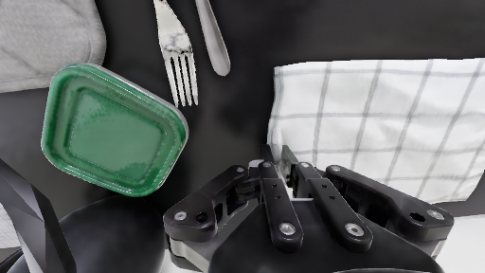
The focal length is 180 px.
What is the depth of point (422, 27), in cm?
13.4
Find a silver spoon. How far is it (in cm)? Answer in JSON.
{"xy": [217, 54], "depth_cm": 13.6}
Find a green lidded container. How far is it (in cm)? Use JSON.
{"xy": [128, 81], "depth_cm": 12.2}
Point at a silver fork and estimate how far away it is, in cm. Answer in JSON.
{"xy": [172, 42], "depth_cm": 13.5}
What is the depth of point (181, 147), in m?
0.139
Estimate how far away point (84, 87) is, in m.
0.119
